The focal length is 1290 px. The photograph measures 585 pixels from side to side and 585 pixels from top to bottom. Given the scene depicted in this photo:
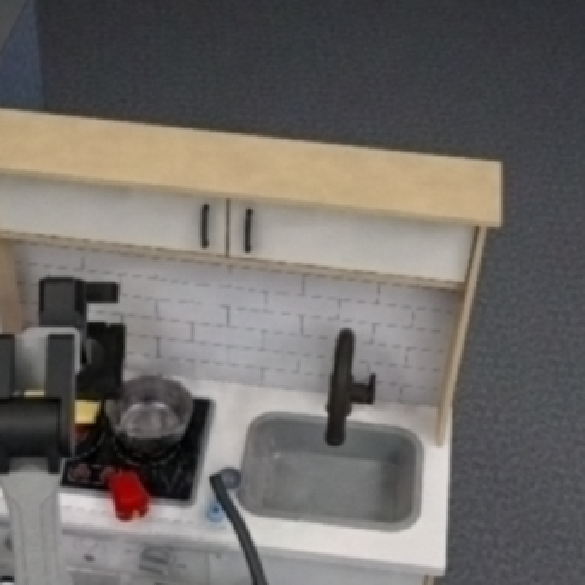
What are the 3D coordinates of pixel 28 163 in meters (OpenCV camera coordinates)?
(-0.306, -0.149, 1.500)

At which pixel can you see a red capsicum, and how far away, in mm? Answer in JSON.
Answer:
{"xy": [130, 495], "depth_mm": 1636}

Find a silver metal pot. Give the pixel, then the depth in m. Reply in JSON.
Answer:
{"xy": [139, 416], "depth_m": 1.788}

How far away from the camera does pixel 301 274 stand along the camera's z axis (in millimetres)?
1697

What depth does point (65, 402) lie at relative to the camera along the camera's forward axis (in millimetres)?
1258

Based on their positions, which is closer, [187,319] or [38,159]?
[38,159]

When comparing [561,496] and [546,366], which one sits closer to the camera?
[561,496]

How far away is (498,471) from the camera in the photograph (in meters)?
2.584

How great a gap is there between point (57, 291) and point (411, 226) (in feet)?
1.421

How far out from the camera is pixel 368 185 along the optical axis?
150.0 centimetres

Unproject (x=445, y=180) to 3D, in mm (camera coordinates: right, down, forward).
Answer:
(178, -130, 1514)

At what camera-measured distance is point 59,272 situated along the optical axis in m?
1.745

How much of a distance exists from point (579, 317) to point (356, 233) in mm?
1490

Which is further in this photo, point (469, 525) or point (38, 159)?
point (469, 525)

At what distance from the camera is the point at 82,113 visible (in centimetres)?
341.0

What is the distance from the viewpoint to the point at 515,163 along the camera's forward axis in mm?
3342

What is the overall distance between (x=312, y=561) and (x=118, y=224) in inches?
19.70

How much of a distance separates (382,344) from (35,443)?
0.640 m

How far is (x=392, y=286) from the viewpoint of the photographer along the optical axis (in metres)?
1.692
